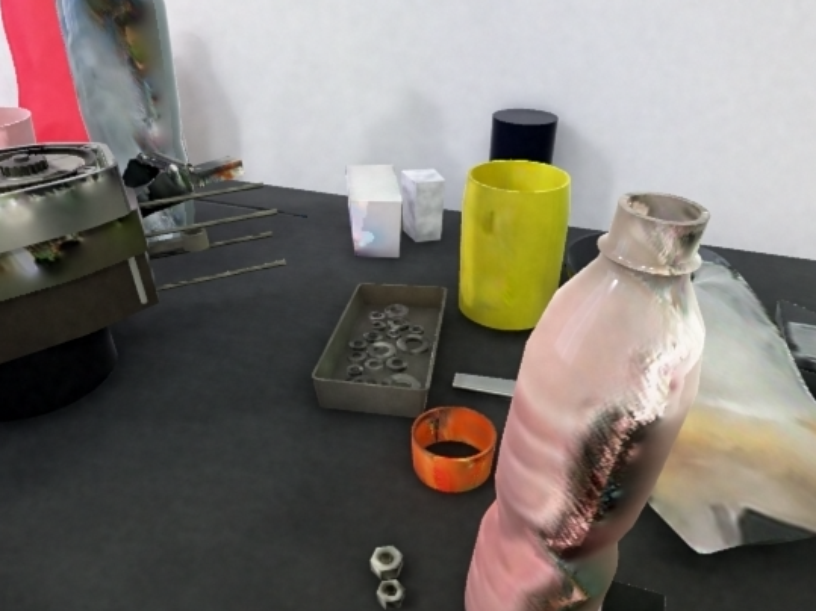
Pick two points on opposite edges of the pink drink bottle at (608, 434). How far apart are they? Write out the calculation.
True size ≈ 5.6 cm
Endpoints: (514, 391), (665, 460)
Apparent size = sqrt((665 - 514)^2 + (460 - 391)^2) = 166 px
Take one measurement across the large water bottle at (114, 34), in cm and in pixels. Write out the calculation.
True size ≈ 8.7 cm
Endpoints: (63, 44), (167, 24)
Apparent size = sqrt((167 - 63)^2 + (44 - 24)^2) = 106 px
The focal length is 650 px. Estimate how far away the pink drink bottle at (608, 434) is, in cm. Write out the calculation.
Depth = focal length * true size / apparent size = 650 * 5.6 / 166 = 21.9 cm
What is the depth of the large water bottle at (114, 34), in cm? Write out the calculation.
Depth = focal length * true size / apparent size = 650 * 8.7 / 106 = 53.3 cm
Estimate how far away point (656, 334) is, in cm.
19.6
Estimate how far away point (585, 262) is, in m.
0.595
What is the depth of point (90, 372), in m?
0.450
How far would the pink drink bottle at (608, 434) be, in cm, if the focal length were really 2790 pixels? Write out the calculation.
Depth = focal length * true size / apparent size = 2790 * 5.6 / 166 = 94.1 cm
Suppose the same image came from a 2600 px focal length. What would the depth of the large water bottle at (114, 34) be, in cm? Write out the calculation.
Depth = focal length * true size / apparent size = 2600 * 8.7 / 106 = 213.4 cm
